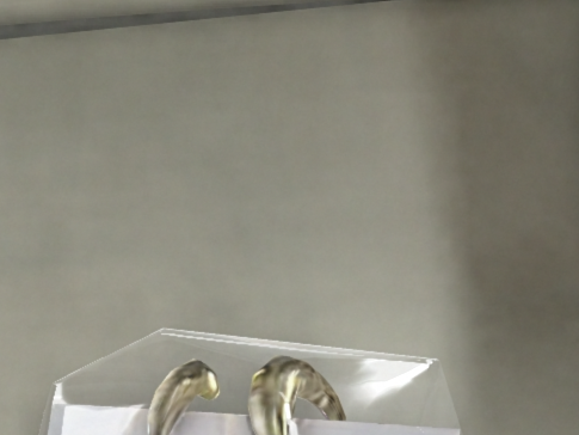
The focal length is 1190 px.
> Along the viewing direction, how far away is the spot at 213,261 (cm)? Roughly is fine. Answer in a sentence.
Along the camera's viewing axis, the spot at 213,261 is 21 centimetres out.
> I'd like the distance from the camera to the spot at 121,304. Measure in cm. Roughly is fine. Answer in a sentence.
The spot at 121,304 lies at roughly 21 centimetres from the camera.
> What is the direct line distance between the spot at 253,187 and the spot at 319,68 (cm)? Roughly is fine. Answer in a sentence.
Measured in 3D, the distance from the spot at 253,187 to the spot at 319,68 is 2 centimetres.
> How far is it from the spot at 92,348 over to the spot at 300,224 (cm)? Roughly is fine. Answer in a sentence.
The actual distance between the spot at 92,348 and the spot at 300,224 is close to 4 centimetres.
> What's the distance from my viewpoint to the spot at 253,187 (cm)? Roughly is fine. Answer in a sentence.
Seen from the camera, the spot at 253,187 lies at a depth of 21 centimetres.
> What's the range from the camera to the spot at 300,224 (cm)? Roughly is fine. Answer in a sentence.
The z-distance from the camera to the spot at 300,224 is 21 centimetres.
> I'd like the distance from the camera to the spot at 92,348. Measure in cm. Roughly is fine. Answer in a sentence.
The distance between the lens and the spot at 92,348 is 21 centimetres.
